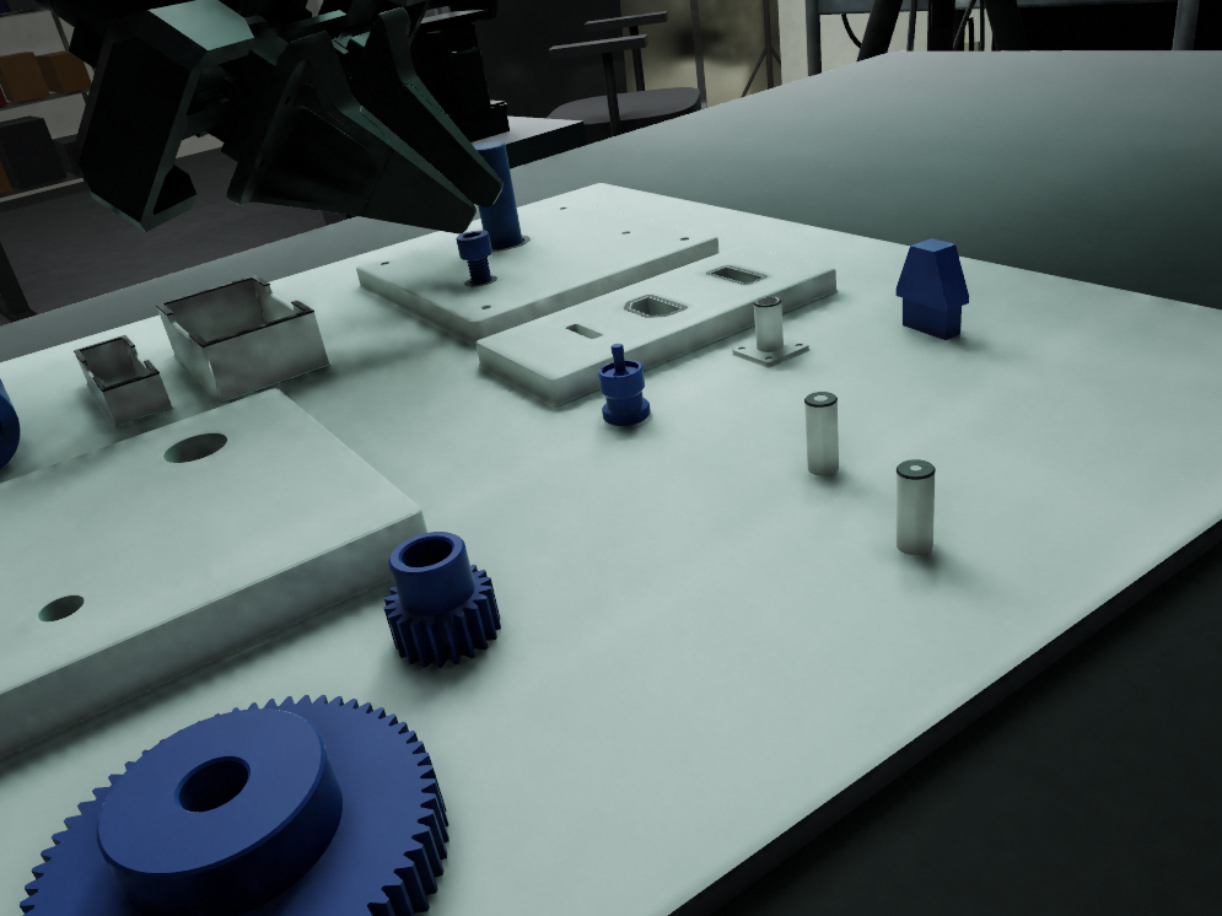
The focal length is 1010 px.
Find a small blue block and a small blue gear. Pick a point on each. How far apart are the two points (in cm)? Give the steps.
Small blue block: pixel (932, 289), depth ≈ 30.0 cm
Small blue gear: pixel (446, 604), depth ≈ 19.8 cm
Gap across the image ≈ 15.1 cm
Depth gap = 30.0 − 19.8 = 10.2 cm
Straight-line distance = √(gap across the image² + depth gap²) = √(15.1² + 10.2²) = 18.2 cm
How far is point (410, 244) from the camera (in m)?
0.484
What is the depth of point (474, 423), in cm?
29.9
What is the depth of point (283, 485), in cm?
25.0
